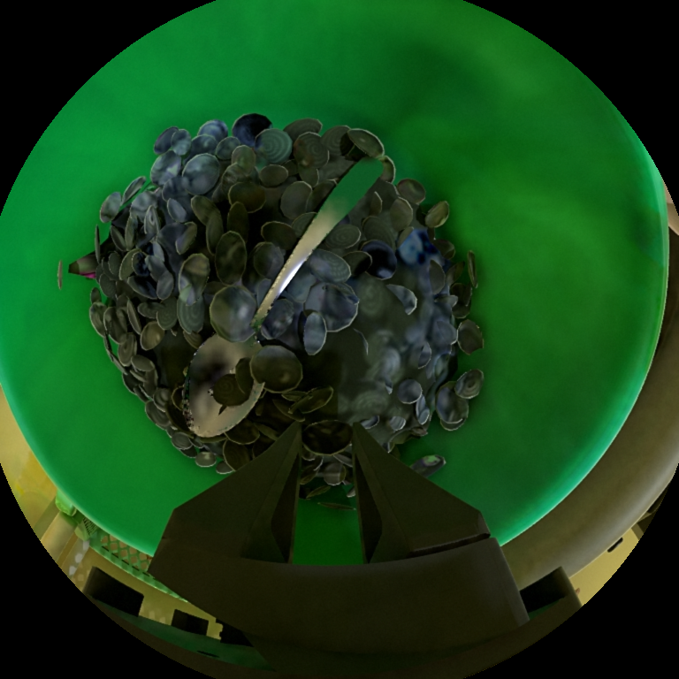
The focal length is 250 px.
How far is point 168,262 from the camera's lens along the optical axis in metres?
0.114

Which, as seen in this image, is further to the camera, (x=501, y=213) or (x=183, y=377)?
(x=183, y=377)

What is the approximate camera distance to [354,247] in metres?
0.124

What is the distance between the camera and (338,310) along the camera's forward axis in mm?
118

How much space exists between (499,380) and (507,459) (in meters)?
0.046

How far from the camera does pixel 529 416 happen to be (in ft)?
0.333

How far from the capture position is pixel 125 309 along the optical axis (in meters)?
0.119

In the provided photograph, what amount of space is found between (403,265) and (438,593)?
141 millimetres

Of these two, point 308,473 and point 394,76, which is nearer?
point 394,76

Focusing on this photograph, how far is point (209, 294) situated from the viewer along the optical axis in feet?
0.365

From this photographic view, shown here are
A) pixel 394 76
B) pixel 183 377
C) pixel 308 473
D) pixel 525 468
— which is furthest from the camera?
pixel 308 473

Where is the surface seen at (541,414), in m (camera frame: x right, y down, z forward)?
(0.104, 0.039, 0.095)

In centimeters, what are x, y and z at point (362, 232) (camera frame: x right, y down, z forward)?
(1.2, -5.8, 12.5)

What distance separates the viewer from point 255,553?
0.121ft

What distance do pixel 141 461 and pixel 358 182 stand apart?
233 mm

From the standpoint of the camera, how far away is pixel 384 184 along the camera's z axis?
0.419ft

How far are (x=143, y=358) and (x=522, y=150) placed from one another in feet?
0.717
